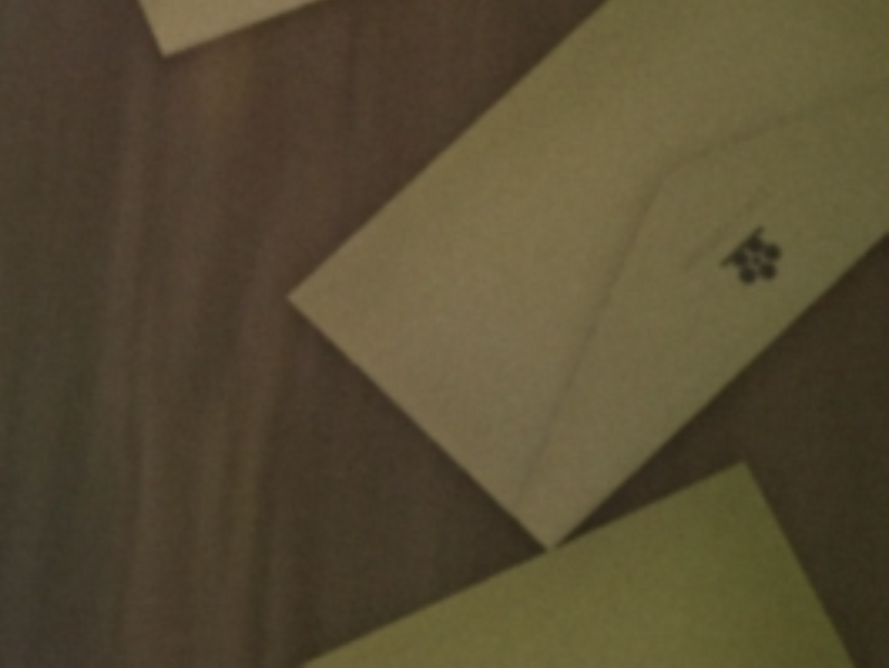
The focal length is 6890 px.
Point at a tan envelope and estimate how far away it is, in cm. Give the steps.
Position in the image: (645, 266)
Endpoints: (541, 60), (791, 325)
Size in pixels = √((791 - 541)² + (325 - 60)²) = 364 px
Real size ≈ 10.8 cm
Depth = focal length · real size / size in pixels = 6890 · 10.8 / 364 = 204.4 cm
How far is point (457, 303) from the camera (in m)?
2.01
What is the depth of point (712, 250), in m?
2.01
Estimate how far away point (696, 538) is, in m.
1.98
